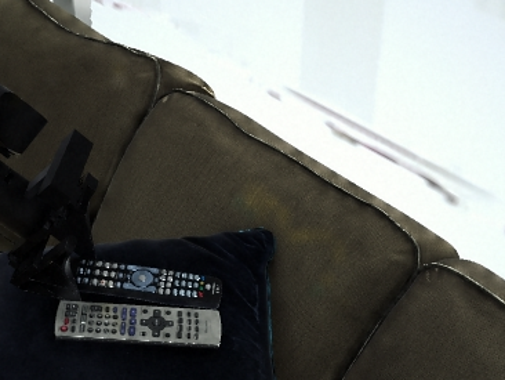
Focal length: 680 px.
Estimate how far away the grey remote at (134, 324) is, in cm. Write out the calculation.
Physical span ~ 19.1 cm
Edge pixels: (55, 319), (220, 330)
Span in pixels = sqrt((220 - 55)**2 + (330 - 319)**2) = 165 px
Distance = focal length * physical span / span in pixels = 680 * 19.1 / 165 = 78.7 cm
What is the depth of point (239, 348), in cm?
83.0
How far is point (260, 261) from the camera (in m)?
0.952
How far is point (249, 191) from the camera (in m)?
1.016
